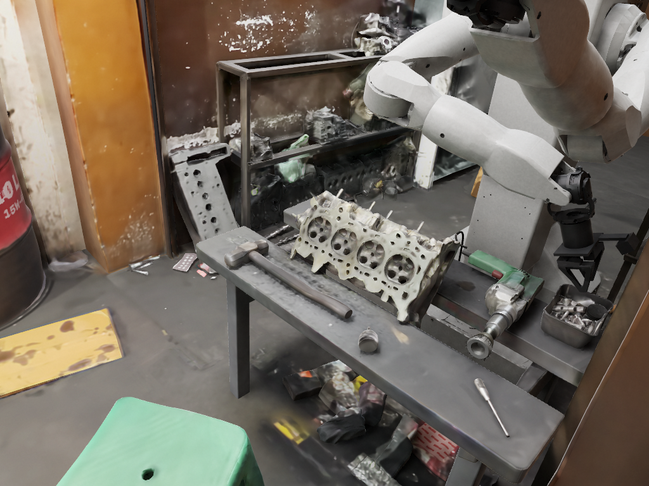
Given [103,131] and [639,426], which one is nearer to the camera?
[639,426]

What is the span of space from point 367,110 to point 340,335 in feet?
5.521

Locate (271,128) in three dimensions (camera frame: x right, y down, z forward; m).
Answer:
(-0.249, -0.538, 2.305)

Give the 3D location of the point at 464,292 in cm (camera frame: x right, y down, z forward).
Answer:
(33.9, 11.9, 118.8)

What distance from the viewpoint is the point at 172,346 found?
5.479ft

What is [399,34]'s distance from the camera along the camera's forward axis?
8.088ft

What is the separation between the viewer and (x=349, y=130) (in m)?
2.446

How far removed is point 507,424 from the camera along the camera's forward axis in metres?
0.852

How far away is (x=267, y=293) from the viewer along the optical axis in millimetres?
1124

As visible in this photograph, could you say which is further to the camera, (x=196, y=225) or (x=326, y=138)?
(x=326, y=138)

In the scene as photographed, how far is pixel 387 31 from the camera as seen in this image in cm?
238.4

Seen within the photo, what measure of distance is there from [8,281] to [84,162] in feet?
1.618

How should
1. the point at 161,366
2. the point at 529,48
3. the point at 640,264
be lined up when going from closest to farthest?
1. the point at 529,48
2. the point at 640,264
3. the point at 161,366

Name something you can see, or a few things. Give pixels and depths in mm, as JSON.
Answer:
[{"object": "yellow board", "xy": [66, 341], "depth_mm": 1693}, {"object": "green power drill", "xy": [507, 306], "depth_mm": 1052}, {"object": "metal rack", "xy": [340, 60], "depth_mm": 2164}, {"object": "foil wrapper", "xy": [366, 471], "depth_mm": 1297}]

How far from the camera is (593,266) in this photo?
973 mm

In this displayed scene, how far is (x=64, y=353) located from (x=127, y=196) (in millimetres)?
619

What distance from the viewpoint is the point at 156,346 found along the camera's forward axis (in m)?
1.678

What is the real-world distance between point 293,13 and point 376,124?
689mm
